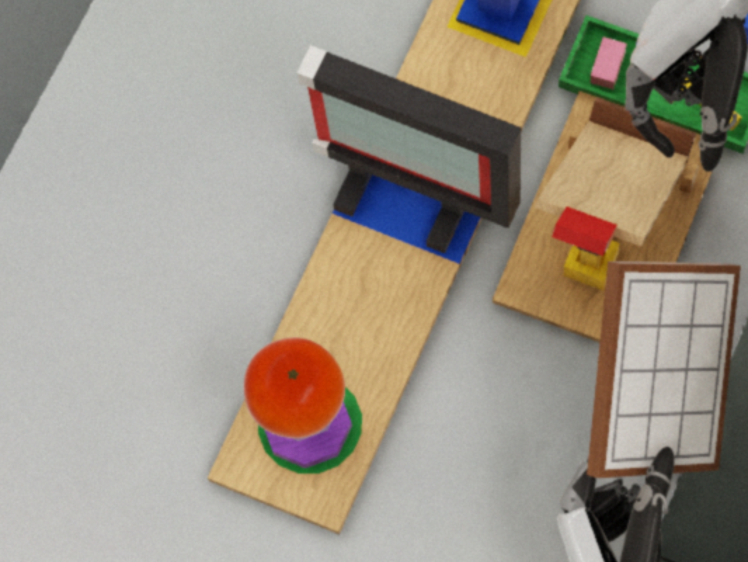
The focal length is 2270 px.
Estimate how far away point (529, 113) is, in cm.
184.3
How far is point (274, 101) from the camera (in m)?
1.844
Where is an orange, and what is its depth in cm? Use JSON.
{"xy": [282, 392], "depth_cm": 162.8}
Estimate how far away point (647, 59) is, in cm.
160.1
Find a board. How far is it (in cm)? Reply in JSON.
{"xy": [682, 389], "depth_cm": 161.6}
